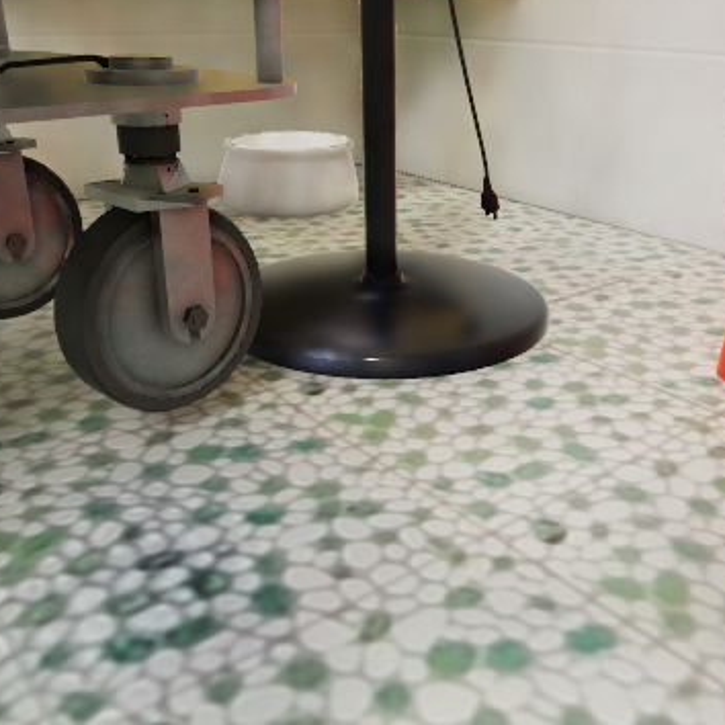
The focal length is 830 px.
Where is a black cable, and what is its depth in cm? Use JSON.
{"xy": [492, 205], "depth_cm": 99.4}
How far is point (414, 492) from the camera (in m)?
0.643
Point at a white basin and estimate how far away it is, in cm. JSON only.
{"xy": [291, 164], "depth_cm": 140.8}
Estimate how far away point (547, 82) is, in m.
1.438
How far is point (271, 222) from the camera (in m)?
1.401
